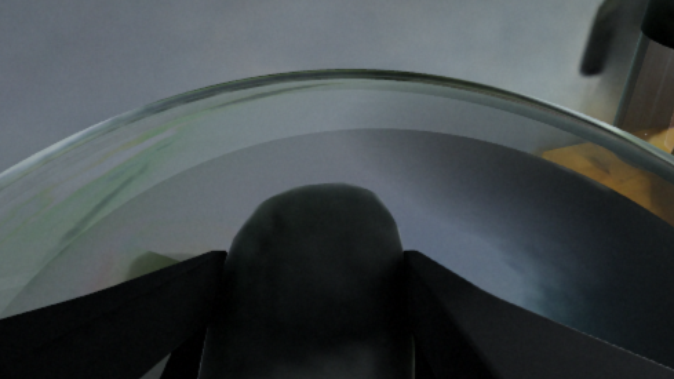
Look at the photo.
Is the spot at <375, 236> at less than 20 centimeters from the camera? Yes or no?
yes
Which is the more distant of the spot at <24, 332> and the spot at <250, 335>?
the spot at <250, 335>
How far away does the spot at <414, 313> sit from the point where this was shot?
7.4 centimeters
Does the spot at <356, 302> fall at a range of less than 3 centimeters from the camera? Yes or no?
no
